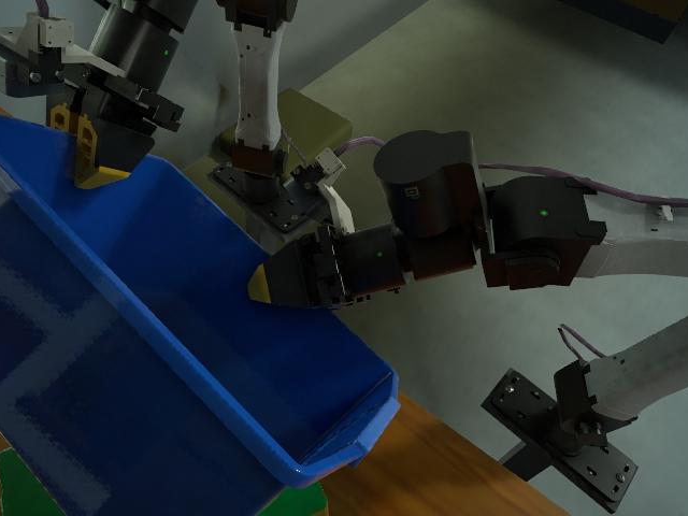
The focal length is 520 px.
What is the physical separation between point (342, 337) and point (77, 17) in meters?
1.433

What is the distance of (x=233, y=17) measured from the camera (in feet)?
2.122

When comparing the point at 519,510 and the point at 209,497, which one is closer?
the point at 209,497

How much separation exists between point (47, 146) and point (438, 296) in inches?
66.92

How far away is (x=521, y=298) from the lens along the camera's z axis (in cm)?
201.2

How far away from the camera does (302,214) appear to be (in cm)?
92.3

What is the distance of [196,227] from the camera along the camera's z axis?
501mm

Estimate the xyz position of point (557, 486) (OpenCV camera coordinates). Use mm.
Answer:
(655, 701, 1595)

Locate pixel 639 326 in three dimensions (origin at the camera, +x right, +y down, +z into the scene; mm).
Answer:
(1133, 262, 1999)

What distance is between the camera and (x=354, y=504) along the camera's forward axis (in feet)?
2.136

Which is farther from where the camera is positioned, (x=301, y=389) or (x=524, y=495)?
(x=524, y=495)

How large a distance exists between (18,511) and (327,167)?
42.5 cm

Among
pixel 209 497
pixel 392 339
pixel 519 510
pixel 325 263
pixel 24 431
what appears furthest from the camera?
pixel 392 339

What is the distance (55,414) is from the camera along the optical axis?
1.000 feet

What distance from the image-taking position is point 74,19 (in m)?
1.435

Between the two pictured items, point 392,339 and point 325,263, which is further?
point 392,339

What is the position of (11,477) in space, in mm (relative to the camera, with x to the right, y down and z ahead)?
(-318, 210, 493)

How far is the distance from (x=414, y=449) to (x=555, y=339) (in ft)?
4.579

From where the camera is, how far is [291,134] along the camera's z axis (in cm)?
226.4

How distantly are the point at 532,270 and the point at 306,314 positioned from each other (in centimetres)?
19.7

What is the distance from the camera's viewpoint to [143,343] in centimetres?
27.6

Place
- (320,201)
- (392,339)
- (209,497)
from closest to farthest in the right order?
(209,497), (320,201), (392,339)

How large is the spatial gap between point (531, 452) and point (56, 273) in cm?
70.6
